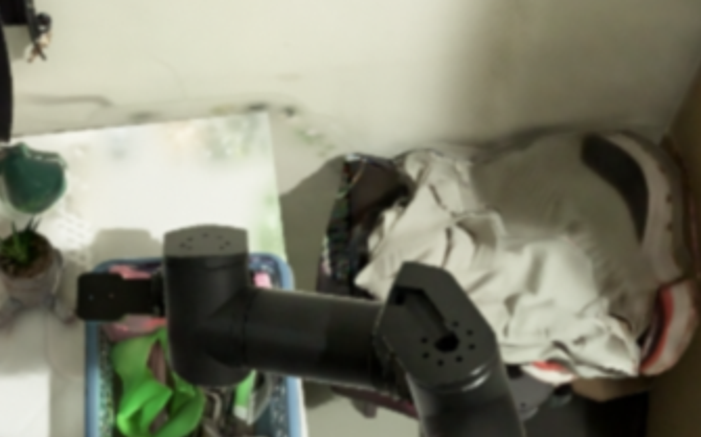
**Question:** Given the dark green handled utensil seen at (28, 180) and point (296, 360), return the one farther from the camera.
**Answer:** The dark green handled utensil seen at (28, 180).

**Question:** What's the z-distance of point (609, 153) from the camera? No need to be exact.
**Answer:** About 212 cm.

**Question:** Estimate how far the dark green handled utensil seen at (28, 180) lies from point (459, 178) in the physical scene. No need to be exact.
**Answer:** About 55 cm.

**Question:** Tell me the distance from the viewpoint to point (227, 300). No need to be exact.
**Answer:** About 148 cm.

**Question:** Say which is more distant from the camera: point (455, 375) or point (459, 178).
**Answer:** Point (459, 178).

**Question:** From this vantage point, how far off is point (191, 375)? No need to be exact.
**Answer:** About 149 cm.

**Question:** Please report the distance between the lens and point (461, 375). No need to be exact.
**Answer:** About 132 cm.

